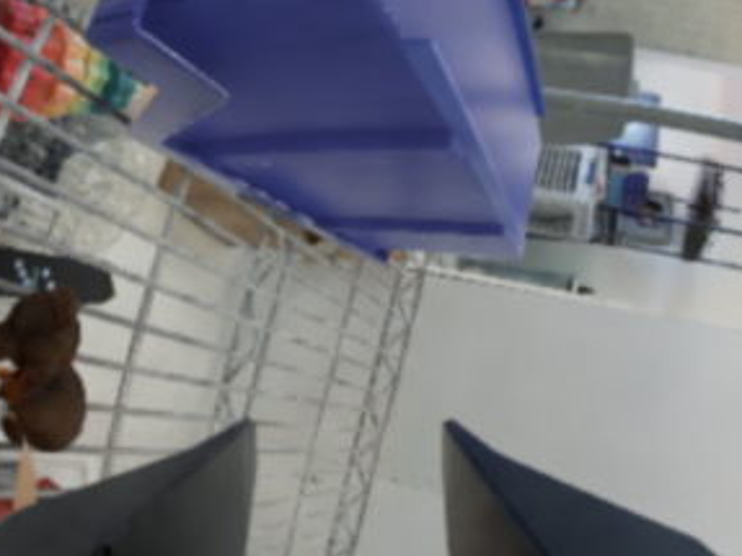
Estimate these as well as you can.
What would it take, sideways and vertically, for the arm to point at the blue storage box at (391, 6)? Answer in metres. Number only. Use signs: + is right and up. [0.010, 0.109]
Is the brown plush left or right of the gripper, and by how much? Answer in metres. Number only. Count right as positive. -0.102
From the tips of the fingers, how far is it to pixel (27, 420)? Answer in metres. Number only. 0.115
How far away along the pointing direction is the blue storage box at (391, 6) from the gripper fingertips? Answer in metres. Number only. 0.006
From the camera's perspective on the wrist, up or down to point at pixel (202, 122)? up
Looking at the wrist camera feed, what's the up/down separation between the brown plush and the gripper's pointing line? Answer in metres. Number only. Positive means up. 0.008
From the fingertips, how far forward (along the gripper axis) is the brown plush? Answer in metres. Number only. 0.025
